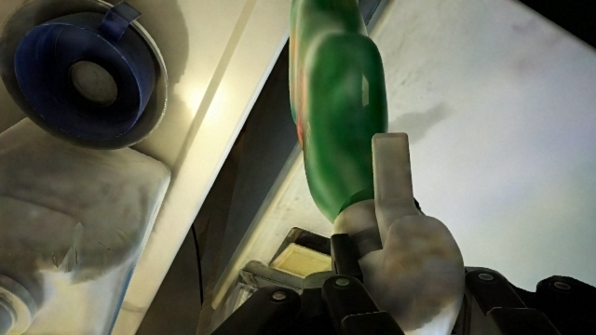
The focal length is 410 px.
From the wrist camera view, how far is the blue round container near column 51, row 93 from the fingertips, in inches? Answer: Approximately 14.0 inches
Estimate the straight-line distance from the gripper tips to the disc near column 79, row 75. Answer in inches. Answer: Approximately 13.7 inches
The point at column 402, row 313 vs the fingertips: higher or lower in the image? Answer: Lower
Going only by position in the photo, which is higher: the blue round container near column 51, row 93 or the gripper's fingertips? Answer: The blue round container near column 51, row 93
